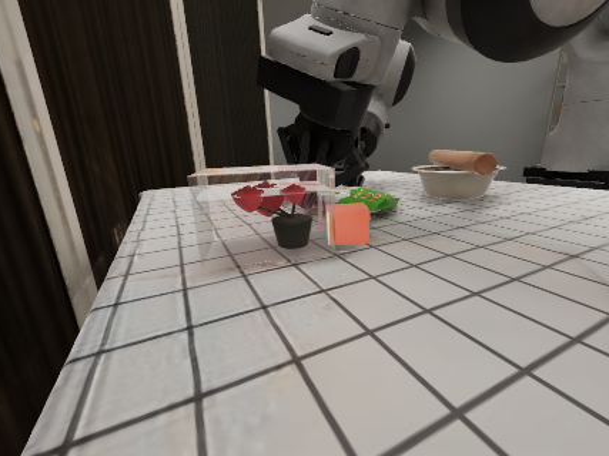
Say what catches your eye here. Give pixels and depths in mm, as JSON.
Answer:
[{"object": "wooden stick", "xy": [474, 161], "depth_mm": 335}, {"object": "clear plastic box", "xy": [280, 225], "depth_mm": 219}]

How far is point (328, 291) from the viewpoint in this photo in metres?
0.176

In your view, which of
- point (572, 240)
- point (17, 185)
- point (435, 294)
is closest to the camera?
point (435, 294)

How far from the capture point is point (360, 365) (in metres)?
0.116

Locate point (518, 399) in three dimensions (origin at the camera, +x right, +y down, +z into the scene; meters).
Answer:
(0.075, 0.060, 0.096)

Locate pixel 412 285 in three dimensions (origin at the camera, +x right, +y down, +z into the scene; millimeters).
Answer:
(70, 37, 178)

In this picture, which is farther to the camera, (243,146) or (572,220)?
(243,146)

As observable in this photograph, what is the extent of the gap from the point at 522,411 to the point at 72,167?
0.809 metres

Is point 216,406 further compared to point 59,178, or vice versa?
point 59,178

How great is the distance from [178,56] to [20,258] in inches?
29.33

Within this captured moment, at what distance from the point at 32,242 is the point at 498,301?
0.757m

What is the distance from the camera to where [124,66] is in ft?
2.458

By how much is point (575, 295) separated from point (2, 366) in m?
0.833

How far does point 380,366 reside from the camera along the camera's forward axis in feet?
0.375

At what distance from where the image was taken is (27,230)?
1.823 ft

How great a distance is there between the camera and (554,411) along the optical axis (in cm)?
9.1

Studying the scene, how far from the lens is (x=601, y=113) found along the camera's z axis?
541mm

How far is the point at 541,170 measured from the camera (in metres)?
0.639
